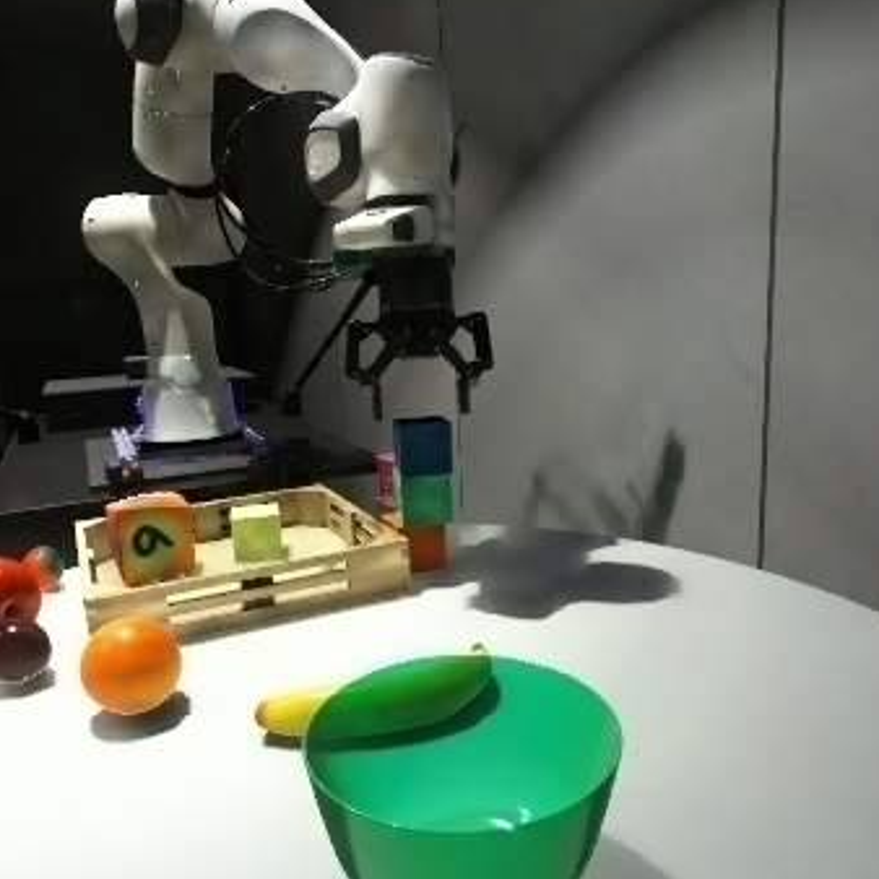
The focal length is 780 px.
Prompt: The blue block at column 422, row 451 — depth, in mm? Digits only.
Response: 803

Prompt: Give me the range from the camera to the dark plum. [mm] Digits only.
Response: 609

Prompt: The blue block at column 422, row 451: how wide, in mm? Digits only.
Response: 65

